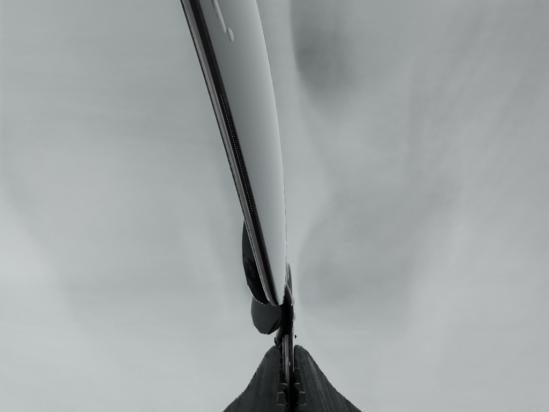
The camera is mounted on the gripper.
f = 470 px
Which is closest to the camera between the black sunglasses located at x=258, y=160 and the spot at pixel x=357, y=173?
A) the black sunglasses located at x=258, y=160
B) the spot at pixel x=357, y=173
A)
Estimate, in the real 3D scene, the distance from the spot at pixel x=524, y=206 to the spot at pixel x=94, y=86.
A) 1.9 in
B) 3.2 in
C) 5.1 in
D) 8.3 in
C)
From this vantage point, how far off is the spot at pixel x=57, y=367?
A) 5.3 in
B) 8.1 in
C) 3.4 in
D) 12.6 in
B)
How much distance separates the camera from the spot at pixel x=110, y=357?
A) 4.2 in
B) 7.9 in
B)
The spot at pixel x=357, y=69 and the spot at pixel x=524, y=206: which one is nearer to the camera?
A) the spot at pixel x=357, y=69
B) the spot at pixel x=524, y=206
A)
